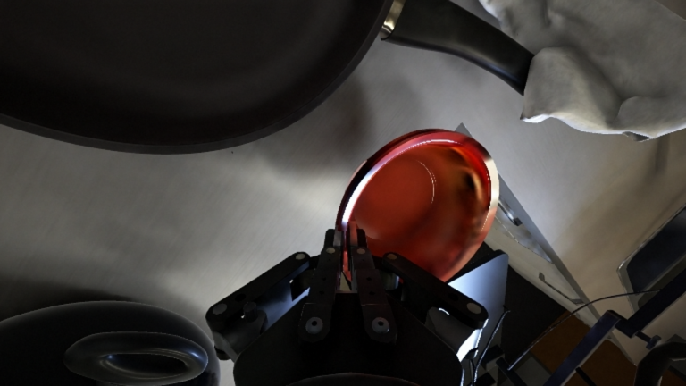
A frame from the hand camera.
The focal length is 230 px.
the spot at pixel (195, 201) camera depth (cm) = 22.5
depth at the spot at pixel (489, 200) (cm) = 21.4
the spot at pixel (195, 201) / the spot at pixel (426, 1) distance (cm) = 25.5
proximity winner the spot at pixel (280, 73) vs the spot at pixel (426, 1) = spot at pixel (426, 1)
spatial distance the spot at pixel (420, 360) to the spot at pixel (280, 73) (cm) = 20.7
